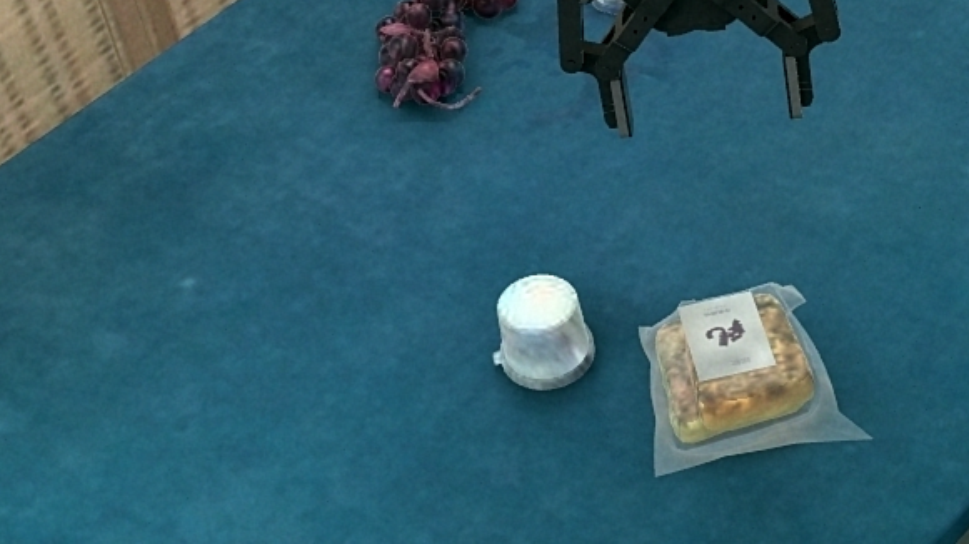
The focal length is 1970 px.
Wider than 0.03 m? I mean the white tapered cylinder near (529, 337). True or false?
true
